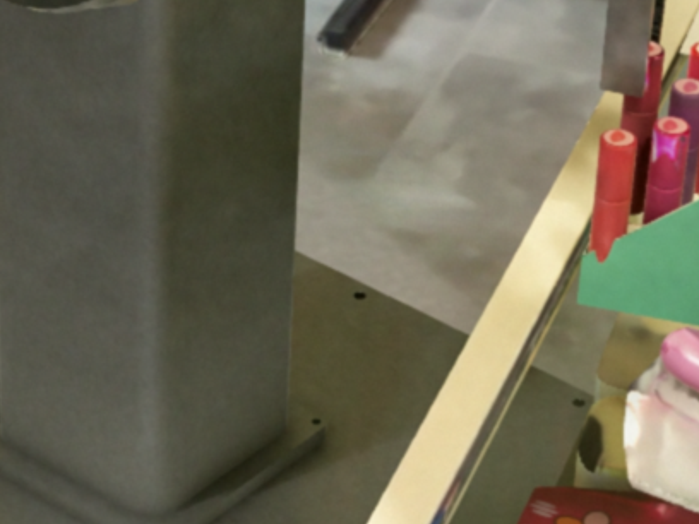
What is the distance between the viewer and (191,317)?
6.398 feet

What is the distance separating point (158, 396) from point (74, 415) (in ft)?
0.267

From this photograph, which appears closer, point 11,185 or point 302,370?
point 11,185

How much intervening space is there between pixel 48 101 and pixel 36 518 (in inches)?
12.02

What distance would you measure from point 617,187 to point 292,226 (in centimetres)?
65.6

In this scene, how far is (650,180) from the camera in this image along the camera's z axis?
4.553 ft

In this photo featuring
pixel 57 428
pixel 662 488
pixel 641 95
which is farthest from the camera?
pixel 57 428

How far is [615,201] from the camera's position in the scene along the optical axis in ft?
4.505

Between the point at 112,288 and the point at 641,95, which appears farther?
the point at 112,288

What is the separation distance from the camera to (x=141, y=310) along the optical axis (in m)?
1.925

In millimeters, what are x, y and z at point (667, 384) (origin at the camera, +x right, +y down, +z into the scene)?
(143, 55, 1353)

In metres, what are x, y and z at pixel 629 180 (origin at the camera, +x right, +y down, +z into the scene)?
(0.127, -0.037, 1.370)

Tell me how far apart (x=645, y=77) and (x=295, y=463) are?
2.544 feet

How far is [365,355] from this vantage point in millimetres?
2203

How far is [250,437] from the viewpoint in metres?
2.069

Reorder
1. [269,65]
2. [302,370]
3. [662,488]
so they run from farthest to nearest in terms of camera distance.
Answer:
[302,370] > [269,65] > [662,488]

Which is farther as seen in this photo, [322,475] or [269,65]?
[322,475]

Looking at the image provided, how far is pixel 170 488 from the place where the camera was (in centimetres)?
201.1

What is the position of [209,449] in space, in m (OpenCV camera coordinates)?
(-0.094, 0.126, 2.032)

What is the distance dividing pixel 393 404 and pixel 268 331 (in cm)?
15.9

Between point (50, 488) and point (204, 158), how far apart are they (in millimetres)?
285

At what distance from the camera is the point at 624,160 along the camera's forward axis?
53.60 inches

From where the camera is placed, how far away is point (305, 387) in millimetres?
2166
